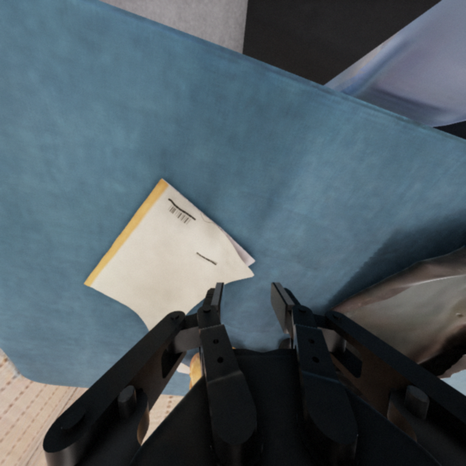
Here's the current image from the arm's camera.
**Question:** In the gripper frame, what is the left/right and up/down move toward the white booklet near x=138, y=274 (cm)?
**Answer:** Move 14.9 cm to the left and 1.5 cm down.

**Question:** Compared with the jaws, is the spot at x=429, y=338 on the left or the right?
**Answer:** Right, as far as I can tell.

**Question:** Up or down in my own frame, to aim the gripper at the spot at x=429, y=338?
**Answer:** To aim directly at the spot at x=429, y=338, the end effector must shift, in its own frame, down.

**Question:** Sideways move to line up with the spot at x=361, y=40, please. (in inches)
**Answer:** 4.7 in to the right or so.

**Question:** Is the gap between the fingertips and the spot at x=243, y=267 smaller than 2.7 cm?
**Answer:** No

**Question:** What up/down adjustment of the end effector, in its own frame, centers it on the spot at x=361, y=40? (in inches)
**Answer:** In the tool frame, the vertical correction needed to align with the spot at x=361, y=40 is 9.8 in up.

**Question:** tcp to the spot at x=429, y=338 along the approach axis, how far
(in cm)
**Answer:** About 14.2 cm, forward only.

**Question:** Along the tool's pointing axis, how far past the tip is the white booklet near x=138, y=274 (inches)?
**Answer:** The white booklet near x=138, y=274: 3.1 in.

